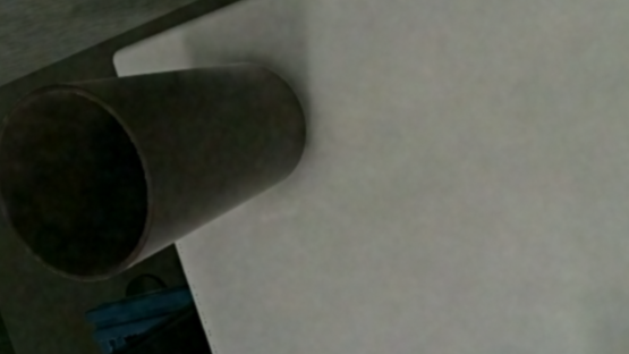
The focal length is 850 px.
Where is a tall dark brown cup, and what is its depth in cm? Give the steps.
Position in the image: (68, 157)
Opposite edges: (141, 73), (161, 249)
Span in pixels = sqrt((161 - 141)**2 + (249 - 73)**2) = 177 px
Physical span ~ 7.3 cm
Distance from the camera = focal length * physical span / span in pixels = 850 * 7.3 / 177 = 35.1 cm
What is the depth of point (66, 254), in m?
0.35
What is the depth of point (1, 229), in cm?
136.3
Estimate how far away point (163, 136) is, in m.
0.32
